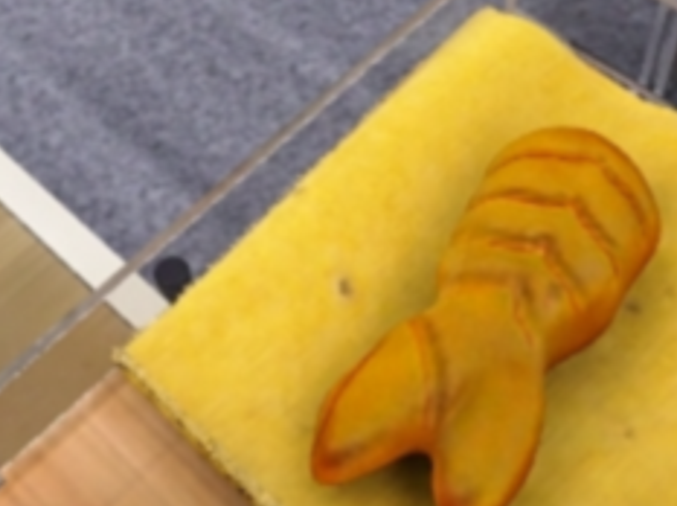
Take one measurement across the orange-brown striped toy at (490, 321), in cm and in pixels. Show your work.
Real size ~ 6.1 cm
Endpoints: (416, 453), (598, 134)
Apparent size = sqrt((598 - 416)**2 + (453 - 134)**2) = 367 px
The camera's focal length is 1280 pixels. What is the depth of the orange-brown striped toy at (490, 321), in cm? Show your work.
Depth = focal length * real size / apparent size = 1280 * 6.1 / 367 = 21.3 cm
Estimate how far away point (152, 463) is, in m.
0.208
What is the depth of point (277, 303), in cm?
21.4
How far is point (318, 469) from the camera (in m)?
0.195
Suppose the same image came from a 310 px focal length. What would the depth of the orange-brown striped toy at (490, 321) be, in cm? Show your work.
Depth = focal length * real size / apparent size = 310 * 6.1 / 367 = 5.2 cm
